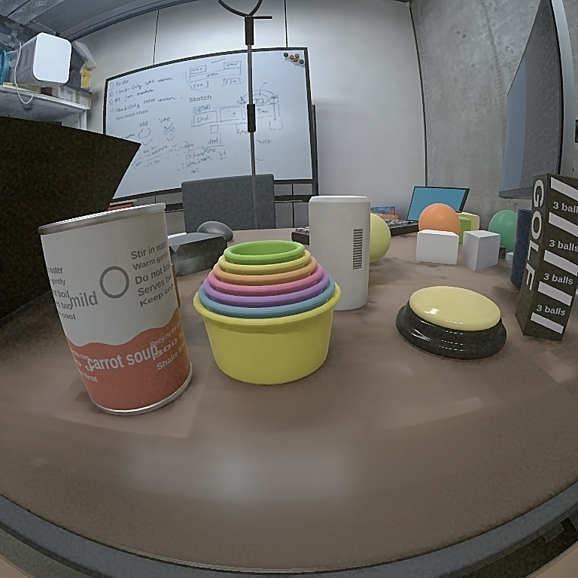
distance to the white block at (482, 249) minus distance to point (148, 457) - 8.7 in.
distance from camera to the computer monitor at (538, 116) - 12.6 in.
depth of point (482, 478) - 3.0 in.
